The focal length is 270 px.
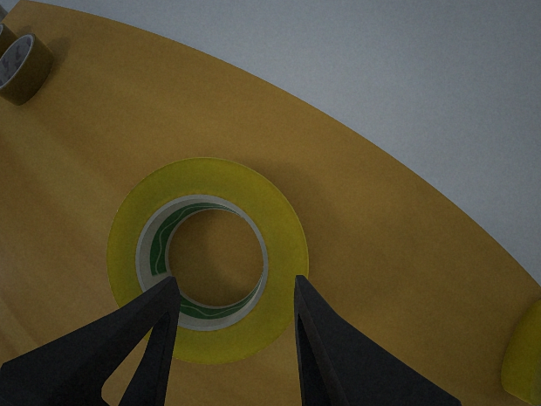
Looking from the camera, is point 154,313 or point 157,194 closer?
point 154,313

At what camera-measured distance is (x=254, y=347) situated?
5.56 inches

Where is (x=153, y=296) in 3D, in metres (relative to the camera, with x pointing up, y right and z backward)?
(-0.031, -0.039, -0.078)

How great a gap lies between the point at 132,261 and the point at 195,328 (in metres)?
0.06

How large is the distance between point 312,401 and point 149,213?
134 millimetres

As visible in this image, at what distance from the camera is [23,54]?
0.21m

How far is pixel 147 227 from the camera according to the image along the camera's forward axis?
150mm

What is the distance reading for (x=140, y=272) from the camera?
0.15 metres

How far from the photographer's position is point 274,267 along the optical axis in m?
0.15

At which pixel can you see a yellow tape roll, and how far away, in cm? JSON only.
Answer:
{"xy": [199, 342], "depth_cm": 14.1}

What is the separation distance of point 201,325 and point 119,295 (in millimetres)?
57

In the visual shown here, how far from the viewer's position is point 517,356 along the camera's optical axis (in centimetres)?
16.6

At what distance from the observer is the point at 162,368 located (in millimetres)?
78

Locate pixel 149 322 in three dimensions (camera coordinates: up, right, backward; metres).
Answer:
(-0.039, -0.039, -0.073)

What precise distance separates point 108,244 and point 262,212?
0.10 meters

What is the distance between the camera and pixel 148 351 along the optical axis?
3.16 inches

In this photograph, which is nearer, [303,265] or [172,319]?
[172,319]

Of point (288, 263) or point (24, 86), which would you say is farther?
point (24, 86)
